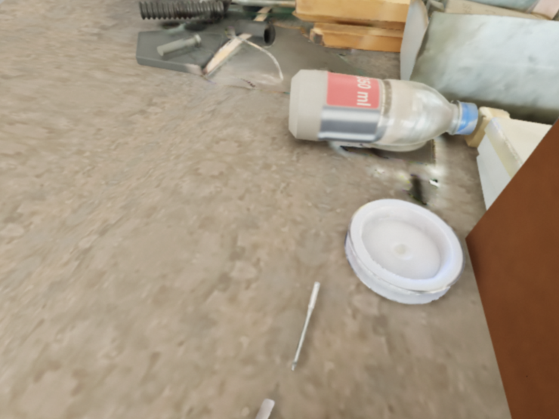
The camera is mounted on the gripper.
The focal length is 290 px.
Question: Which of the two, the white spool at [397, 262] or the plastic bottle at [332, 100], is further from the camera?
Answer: I think the plastic bottle.

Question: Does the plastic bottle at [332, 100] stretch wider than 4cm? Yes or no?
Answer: Yes.

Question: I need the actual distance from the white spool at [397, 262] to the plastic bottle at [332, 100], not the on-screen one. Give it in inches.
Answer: About 5.8in.

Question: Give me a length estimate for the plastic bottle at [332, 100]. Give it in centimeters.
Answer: That's around 16.7cm.

